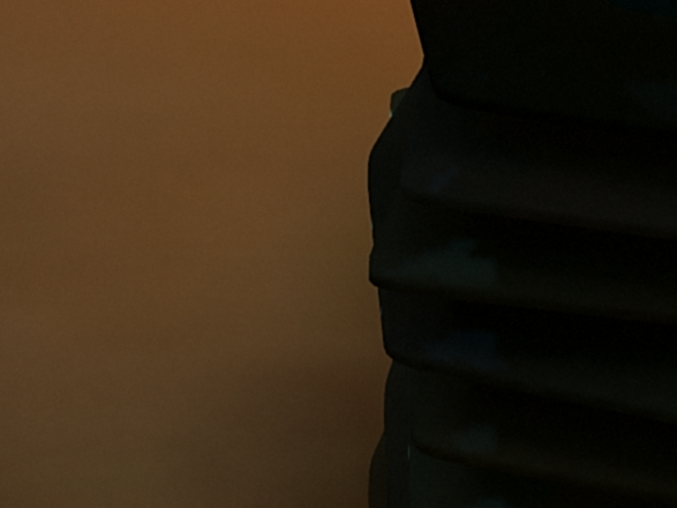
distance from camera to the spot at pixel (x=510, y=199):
19.8 in
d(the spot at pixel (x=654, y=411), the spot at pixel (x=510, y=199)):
1.2 in
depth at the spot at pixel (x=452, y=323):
20.5 in
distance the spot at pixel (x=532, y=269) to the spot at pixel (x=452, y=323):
0.6 in
